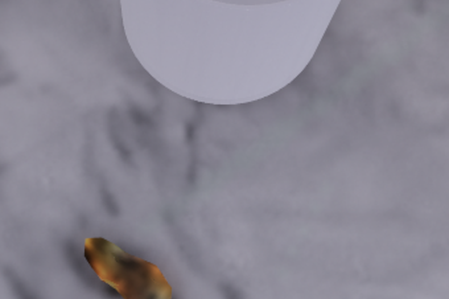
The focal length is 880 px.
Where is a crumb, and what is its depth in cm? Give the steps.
Position in the image: (135, 277)
Edges: (84, 254), (171, 298)
Apparent span = sqrt((171 - 84)**2 + (298 - 254)**2) = 97 px
Actual span ~ 2.1 cm
Distance from the camera = focal length * actual span / apparent span = 880 * 2.1 / 97 = 19.1 cm
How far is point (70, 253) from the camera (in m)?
0.193
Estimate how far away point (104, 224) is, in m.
0.194
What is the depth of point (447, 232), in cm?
19.4
